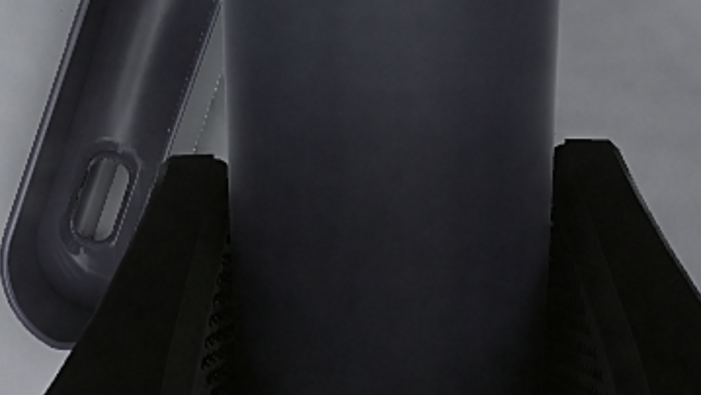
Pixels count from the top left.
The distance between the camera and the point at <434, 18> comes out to 11.3 centimetres.
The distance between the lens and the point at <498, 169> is 11.8 centimetres.
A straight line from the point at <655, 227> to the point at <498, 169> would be 1.7 centimetres long.
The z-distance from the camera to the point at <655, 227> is 12.7 centimetres.
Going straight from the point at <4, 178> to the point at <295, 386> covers 24.1 centimetres.
